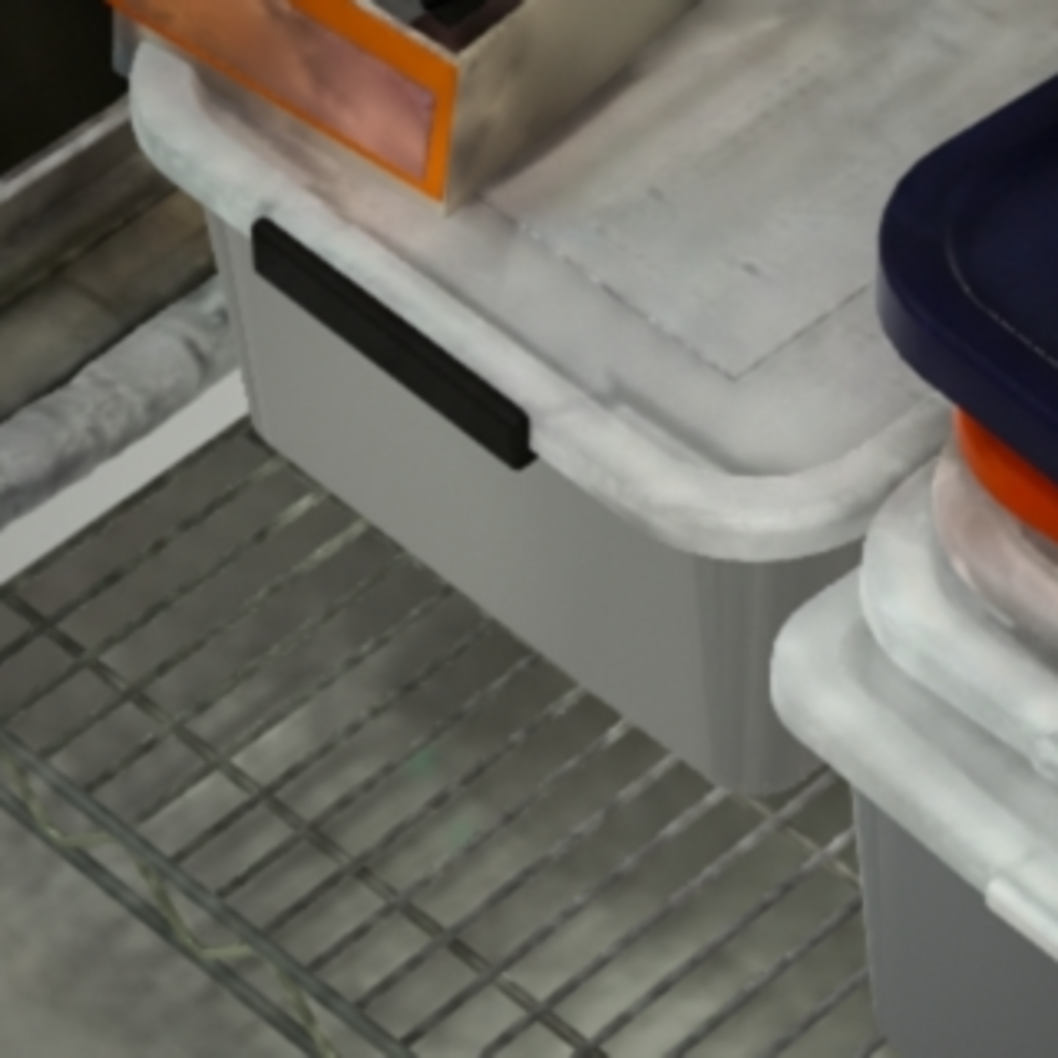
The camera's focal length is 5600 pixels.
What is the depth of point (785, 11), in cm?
171.4
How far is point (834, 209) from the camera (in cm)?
165.3
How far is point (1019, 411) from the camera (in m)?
1.510
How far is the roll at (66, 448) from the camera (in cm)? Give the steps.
Actual size ~ 4.0 cm
Endpoints: (35, 403), (107, 508)
Size in the image = sqrt((107 - 35)**2 + (508 - 403)**2) = 127 px
Depth = focal length * actual size / size in the image = 5600 * 4.0 / 127 = 176.4 cm
